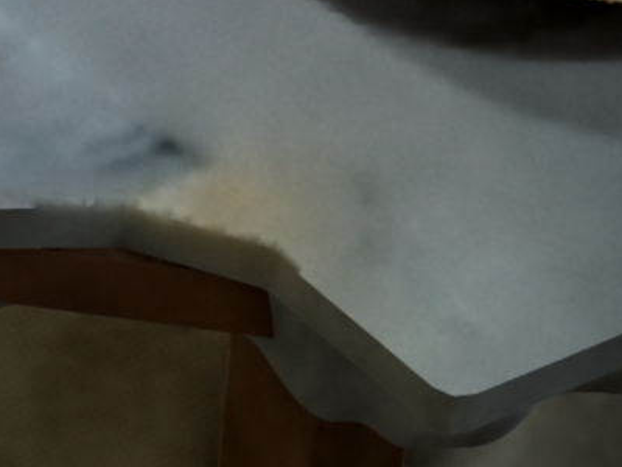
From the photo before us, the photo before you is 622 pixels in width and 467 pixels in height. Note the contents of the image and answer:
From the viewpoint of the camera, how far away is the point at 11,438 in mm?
1184

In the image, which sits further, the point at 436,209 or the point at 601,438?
the point at 601,438

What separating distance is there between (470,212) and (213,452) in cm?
23.8

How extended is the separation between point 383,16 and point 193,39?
0.05 meters

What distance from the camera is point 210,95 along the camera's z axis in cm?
97.6

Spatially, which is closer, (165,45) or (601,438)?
(165,45)

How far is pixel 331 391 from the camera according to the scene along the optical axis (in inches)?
39.89

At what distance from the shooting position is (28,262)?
100.2 cm

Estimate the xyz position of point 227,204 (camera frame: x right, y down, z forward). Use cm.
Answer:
(-2.2, -0.7, 97.5)

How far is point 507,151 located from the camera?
3.220 ft

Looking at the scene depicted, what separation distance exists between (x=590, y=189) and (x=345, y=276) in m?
0.07

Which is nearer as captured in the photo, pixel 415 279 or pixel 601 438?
pixel 415 279

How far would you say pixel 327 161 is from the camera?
0.97 meters

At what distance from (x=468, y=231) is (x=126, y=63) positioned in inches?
3.93

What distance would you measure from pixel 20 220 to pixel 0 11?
5.6 cm

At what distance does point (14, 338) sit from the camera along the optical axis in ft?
3.94

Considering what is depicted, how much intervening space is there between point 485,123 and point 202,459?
0.24 meters

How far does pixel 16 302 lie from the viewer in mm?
1021

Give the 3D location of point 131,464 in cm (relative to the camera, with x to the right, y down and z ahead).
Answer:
(-5.7, 7.3, 118.1)

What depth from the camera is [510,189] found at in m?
0.98

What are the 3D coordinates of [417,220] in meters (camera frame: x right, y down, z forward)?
(0.027, -0.003, 0.967)
